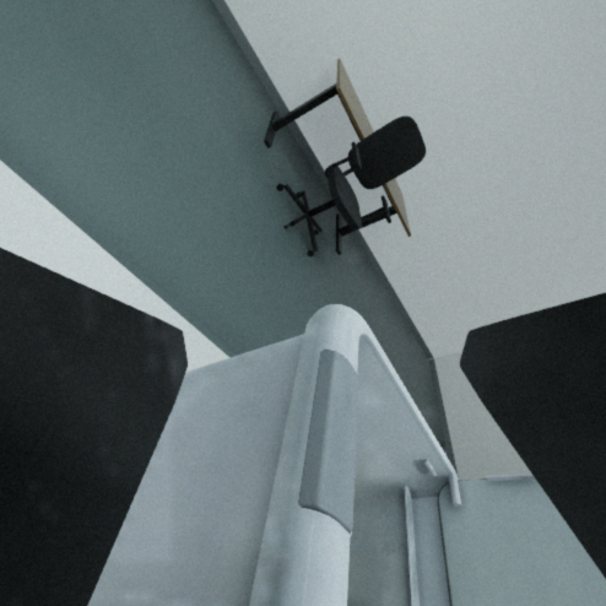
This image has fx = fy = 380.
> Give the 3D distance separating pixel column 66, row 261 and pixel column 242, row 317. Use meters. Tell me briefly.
That's roughly 1.632m.
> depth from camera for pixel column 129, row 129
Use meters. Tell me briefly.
I'd say 1.712m.
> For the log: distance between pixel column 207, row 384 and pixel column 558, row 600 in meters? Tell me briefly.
Just about 0.257m.
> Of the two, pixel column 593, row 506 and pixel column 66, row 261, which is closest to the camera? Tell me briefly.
The nearer one is pixel column 593, row 506.
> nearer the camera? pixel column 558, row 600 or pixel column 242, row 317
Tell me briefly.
Closer: pixel column 558, row 600
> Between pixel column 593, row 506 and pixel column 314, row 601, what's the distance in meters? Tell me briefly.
Approximately 0.088m.
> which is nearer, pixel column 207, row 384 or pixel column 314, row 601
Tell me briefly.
Looks like pixel column 314, row 601.
